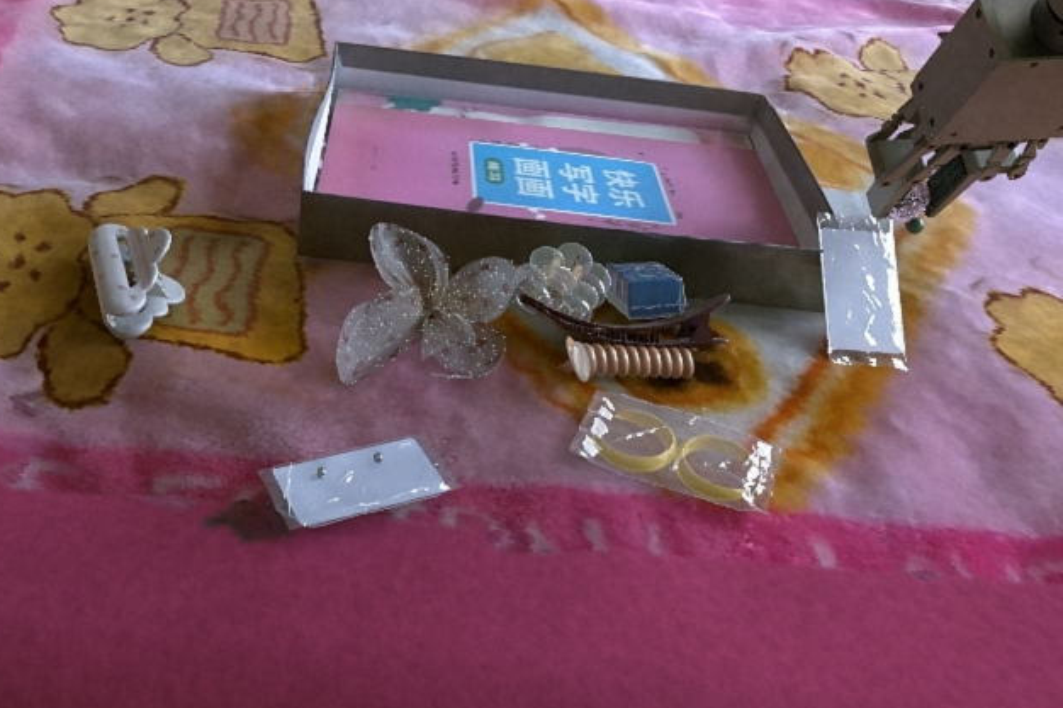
range the white card @ <856, 308> to the yellow hoop earrings @ <642, 438>	17.7 cm
range the stud earrings @ <303, 488> to the sheer hair accessory @ <461, 333>	14.1 cm
the white card @ <856, 308> camera depth	66.2 cm
breadth of the white card @ <856, 308>	4.3 cm
the stud earrings @ <303, 488> estimated length	7.8 cm
physical length of the yellow hoop earrings @ <642, 438>	9.2 cm
